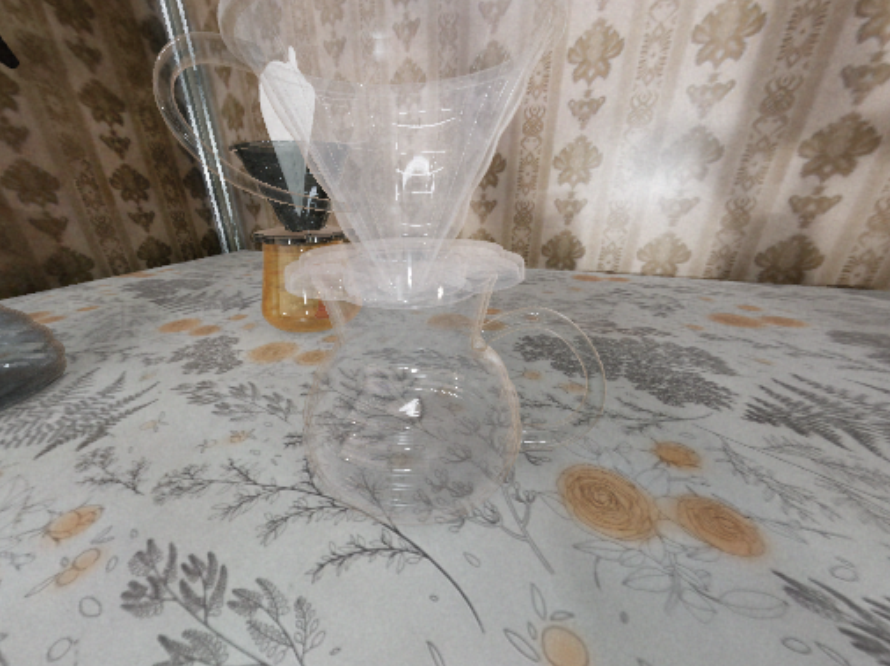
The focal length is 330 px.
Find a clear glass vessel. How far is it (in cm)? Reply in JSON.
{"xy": [405, 398], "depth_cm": 12.1}
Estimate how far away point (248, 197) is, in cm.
78.9
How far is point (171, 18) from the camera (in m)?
0.641
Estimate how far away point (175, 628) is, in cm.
10.7
